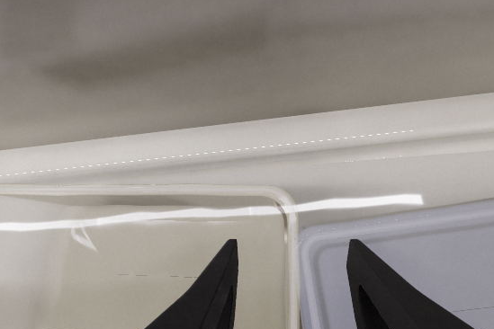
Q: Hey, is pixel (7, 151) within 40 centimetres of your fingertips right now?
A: yep
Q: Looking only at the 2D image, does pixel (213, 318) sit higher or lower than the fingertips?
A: lower
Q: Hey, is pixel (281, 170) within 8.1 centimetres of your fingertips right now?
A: yep
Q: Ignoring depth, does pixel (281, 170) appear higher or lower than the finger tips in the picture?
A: higher
